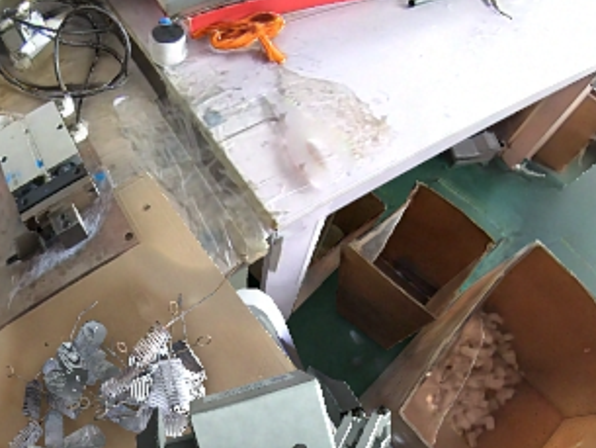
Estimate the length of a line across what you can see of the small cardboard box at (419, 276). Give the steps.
Actual size ~ 23.9 cm
Edges: (362, 232), (451, 301)
Size in pixels = sqrt((451 - 362)**2 + (301 - 232)**2) = 113 px
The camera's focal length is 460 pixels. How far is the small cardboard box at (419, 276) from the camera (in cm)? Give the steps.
Distance = focal length * actual size / size in pixels = 460 * 23.9 / 113 = 97.3 cm
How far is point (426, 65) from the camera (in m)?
0.655
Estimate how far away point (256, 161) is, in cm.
54.7
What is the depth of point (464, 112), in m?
0.630
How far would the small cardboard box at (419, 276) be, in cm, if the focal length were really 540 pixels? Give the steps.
Distance = focal length * actual size / size in pixels = 540 * 23.9 / 113 = 114.2 cm
